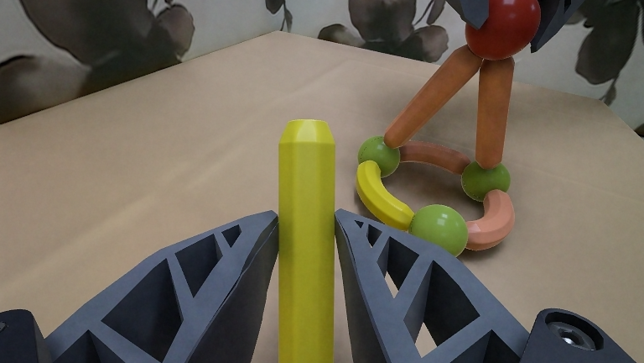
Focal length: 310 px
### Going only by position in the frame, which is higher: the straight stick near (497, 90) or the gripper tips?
the straight stick near (497, 90)

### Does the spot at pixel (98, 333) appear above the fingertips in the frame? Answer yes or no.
no

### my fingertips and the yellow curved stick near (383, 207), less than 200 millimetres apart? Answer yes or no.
yes

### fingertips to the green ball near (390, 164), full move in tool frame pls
right 57 millimetres; down 24 millimetres; forward 132 millimetres

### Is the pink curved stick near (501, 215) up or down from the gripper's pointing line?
down

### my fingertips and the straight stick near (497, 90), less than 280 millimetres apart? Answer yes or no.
yes

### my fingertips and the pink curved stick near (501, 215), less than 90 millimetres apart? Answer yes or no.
no

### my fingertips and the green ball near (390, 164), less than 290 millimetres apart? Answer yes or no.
yes

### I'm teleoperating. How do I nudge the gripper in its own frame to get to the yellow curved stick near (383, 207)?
right 44 millimetres; down 36 millimetres; forward 83 millimetres

